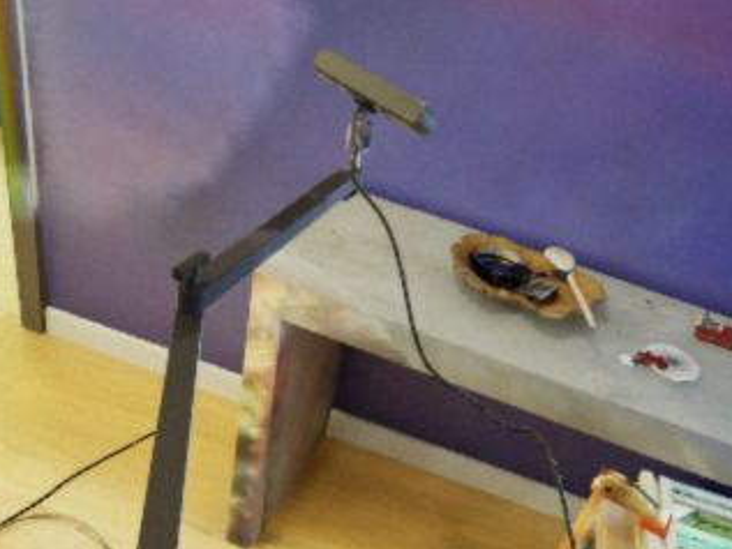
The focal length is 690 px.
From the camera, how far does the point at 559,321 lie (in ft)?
4.214

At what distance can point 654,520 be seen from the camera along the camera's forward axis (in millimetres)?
794

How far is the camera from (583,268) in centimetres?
148.6

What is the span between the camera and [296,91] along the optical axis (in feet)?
5.075

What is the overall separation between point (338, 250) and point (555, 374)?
0.485m

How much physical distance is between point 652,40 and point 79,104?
1.313 metres

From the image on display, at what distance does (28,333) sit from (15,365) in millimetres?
146

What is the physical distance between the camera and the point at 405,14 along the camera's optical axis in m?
1.390

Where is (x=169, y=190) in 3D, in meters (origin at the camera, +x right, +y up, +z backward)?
(-0.479, 0.207, -1.787)

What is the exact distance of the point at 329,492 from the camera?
181.2 cm

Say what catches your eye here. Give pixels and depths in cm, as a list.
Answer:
- white coaster [682,372]: 119.5 cm
- red toy trailer [723,331]: 131.1 cm

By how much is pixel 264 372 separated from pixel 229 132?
605 millimetres

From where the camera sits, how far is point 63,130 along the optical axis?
1810 mm

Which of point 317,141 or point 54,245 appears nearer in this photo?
point 317,141

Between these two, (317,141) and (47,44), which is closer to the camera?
(317,141)

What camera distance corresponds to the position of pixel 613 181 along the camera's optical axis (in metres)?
1.394

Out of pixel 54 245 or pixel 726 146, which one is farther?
pixel 54 245

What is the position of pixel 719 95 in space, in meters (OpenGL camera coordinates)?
(0.666, 0.338, -1.252)
